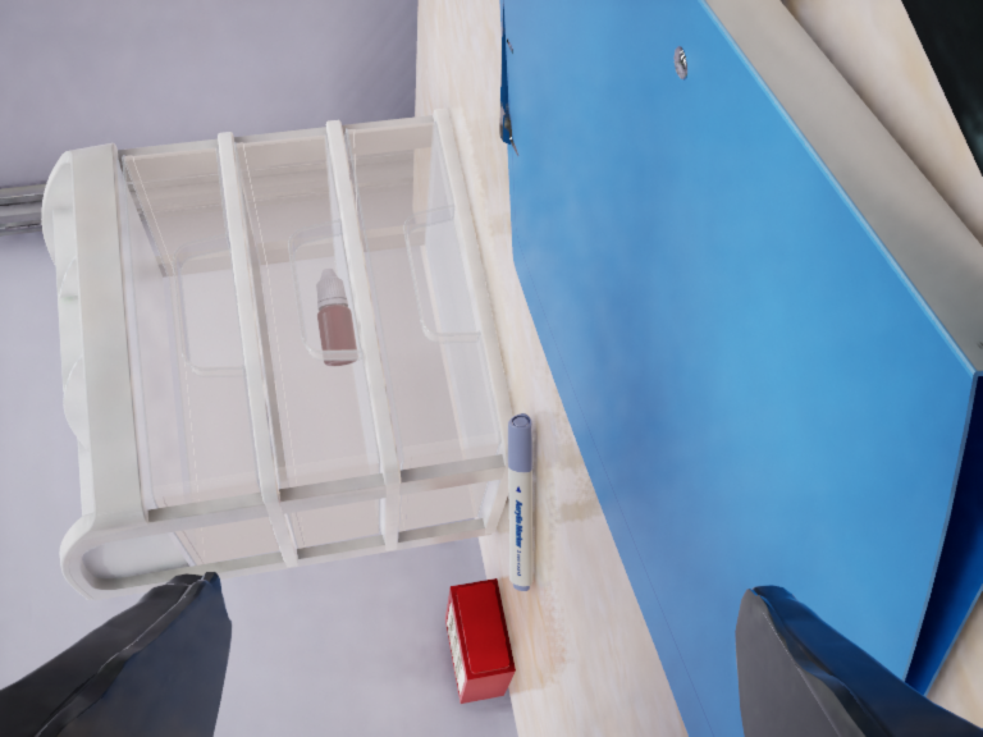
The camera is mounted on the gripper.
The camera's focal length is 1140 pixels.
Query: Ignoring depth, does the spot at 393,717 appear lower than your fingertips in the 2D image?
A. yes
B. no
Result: A.
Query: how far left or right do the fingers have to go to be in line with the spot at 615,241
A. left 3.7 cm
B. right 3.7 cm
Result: B.
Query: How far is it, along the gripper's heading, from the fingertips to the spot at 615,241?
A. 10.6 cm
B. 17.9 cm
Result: B.
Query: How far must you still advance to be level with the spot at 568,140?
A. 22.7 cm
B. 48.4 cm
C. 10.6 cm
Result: A.
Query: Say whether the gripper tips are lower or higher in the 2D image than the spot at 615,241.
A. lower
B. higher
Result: A.
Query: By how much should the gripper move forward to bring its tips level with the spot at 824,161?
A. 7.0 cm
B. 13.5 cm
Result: A.
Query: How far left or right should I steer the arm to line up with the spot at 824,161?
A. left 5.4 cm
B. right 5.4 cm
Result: B.
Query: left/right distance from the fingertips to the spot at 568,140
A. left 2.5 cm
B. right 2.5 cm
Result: B.
